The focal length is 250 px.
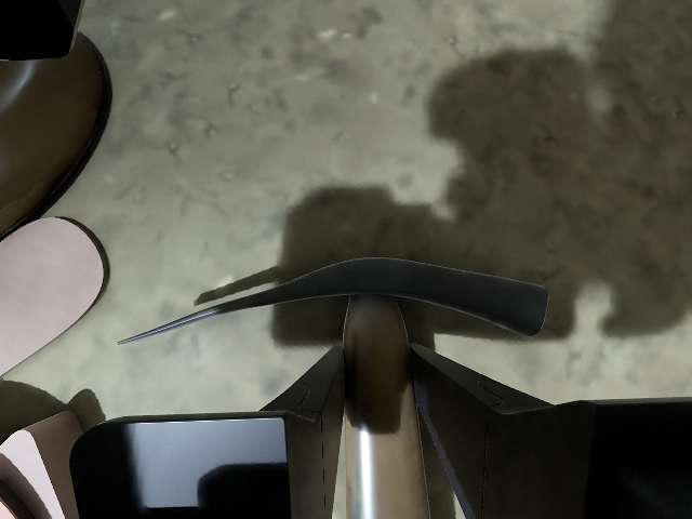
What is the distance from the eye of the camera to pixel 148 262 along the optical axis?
0.131 meters

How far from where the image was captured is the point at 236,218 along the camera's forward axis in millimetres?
134

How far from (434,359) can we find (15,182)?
20.6cm

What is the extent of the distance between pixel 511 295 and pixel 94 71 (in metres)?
0.238

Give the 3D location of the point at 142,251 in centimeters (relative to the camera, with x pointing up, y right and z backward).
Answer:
(0.4, -10.7, -13.2)

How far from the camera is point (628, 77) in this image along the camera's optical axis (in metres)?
0.148

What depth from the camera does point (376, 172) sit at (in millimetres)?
139

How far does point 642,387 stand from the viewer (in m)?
0.125

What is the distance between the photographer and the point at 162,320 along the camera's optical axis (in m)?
0.127

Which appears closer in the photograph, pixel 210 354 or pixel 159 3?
pixel 210 354

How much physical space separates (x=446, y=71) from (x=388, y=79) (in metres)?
0.034

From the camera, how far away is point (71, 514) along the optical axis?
0.335 ft

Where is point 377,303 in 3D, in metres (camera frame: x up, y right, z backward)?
(-0.017, 0.012, -0.098)

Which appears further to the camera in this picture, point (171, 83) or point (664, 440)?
point (171, 83)

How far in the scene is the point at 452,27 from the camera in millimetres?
151

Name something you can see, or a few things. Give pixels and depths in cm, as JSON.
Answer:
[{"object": "brown wooden handled hammer", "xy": [388, 422], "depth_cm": 8.8}]

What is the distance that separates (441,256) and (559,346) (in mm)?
74

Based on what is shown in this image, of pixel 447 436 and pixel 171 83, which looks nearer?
pixel 447 436
